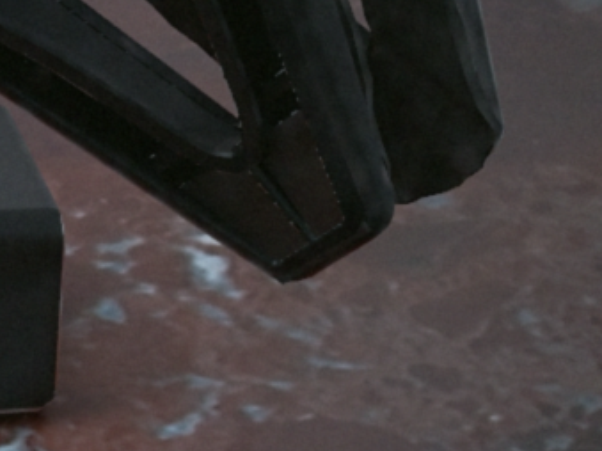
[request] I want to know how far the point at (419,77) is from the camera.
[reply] Around 50.3 cm
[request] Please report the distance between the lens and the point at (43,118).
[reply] Around 49.2 cm
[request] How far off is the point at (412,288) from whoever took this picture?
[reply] Around 63.6 cm
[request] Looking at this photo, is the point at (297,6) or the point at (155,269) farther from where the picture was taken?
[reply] The point at (155,269)
